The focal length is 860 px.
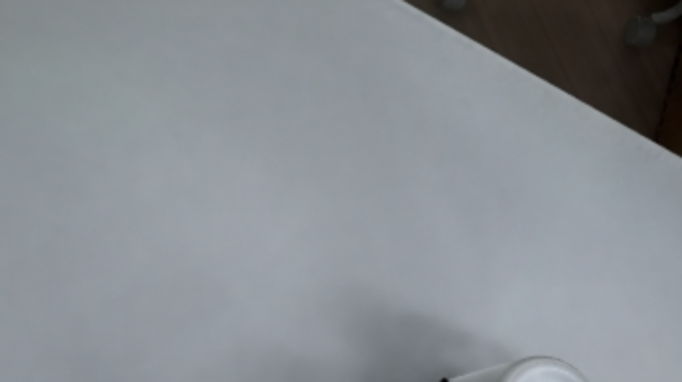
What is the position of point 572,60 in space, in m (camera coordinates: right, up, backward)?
(0.470, 0.265, -1.724)

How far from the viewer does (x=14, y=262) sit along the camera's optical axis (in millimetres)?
510

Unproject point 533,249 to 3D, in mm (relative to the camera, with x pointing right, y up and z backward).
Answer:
(144, -44, -633)

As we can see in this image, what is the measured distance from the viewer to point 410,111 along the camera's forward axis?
0.64 meters

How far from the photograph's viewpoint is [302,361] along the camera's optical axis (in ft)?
1.78

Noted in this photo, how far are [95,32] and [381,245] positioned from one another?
0.770 feet

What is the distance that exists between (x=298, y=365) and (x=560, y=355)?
196mm

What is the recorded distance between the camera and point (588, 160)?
2.244ft

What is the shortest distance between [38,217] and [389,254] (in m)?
0.22

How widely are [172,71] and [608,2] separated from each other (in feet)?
4.74

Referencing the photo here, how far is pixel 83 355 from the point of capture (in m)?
0.50

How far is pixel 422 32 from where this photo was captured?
67.7 cm

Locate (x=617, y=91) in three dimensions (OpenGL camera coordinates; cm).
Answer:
(56.9, 20.4, -173.5)

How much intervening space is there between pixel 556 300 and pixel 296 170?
214 millimetres

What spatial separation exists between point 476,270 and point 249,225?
0.543ft

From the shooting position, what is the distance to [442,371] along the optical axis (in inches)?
22.45

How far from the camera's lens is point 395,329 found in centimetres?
57.1

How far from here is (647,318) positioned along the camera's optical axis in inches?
25.33
